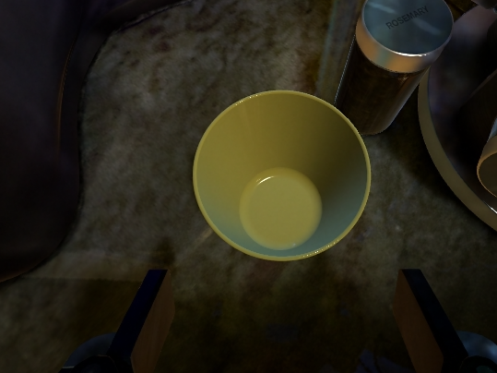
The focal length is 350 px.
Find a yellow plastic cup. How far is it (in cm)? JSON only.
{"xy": [258, 174], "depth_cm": 23.1}
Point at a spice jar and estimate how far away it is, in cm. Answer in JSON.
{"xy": [376, 96], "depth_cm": 19.6}
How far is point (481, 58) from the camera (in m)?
0.238
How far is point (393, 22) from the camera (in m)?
0.166
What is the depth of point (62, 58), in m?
0.235
